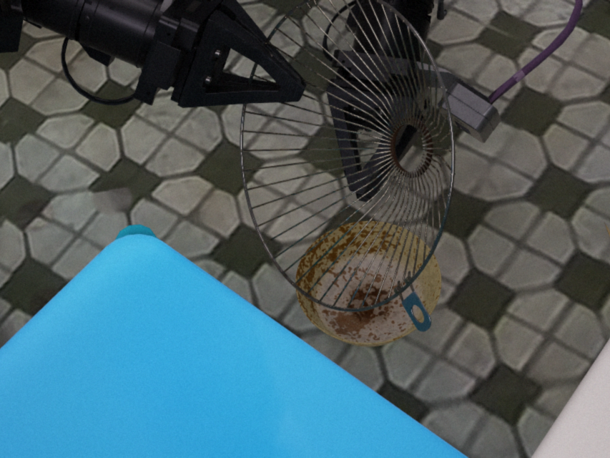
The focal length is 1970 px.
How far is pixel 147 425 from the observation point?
0.995m

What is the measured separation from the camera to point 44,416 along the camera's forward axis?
100.1cm

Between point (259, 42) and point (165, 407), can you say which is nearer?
point (165, 407)

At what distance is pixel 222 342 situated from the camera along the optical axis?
3.346 feet

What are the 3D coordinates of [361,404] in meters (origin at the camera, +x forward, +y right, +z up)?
(0.996, 0.029, -0.089)

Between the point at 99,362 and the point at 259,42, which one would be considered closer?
the point at 99,362

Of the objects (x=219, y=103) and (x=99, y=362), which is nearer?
(x=99, y=362)

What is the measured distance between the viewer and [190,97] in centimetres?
133.9

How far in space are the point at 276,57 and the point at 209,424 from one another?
40.7 centimetres

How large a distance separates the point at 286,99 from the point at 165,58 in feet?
0.304

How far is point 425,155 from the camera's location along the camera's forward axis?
1.308 meters

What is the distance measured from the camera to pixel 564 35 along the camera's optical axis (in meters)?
1.581

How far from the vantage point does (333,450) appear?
3.223 feet

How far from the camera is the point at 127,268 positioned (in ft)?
3.438

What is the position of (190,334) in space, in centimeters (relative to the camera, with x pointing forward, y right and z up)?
(102.3, -5.9, -5.5)

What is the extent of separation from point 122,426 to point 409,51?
61.3 cm
